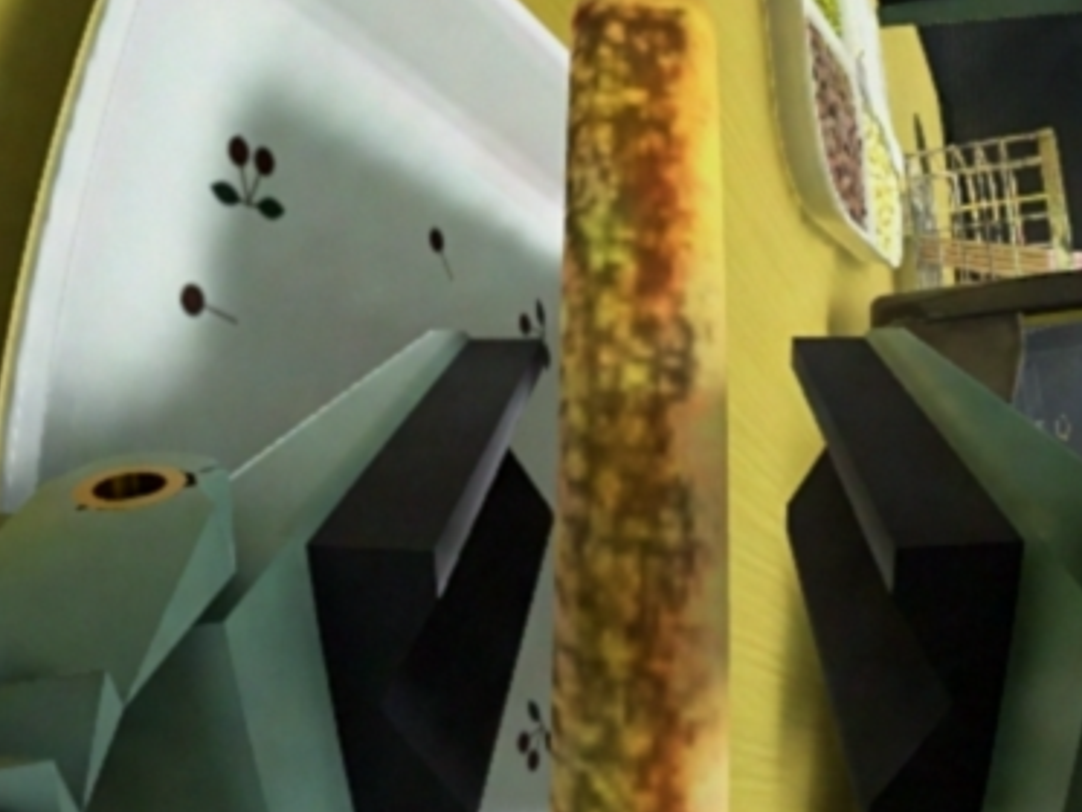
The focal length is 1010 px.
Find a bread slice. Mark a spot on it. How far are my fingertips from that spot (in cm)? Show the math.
Where the fingertips would meet: at (667, 441), depth ≈ 10.2 cm
Bread slice: at (645, 801), depth ≈ 7.6 cm
Forward = object depth − fingertip depth = 7.6 − 10.2 = -2.6 cm
Right of the fingertips ≈ -0.1 cm
Down from the fingertips ≈ 2.7 cm
Straight-line distance = √(forward² + right² + down²) = √((-2.6)² + (-0.1)² + 2.7²) = 3.7 cm
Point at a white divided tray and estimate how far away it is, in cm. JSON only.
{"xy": [790, 114], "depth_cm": 36.4}
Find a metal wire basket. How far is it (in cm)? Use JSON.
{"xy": [915, 268], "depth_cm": 54.5}
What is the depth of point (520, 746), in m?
0.159
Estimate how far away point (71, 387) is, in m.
0.092
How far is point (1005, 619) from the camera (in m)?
0.054
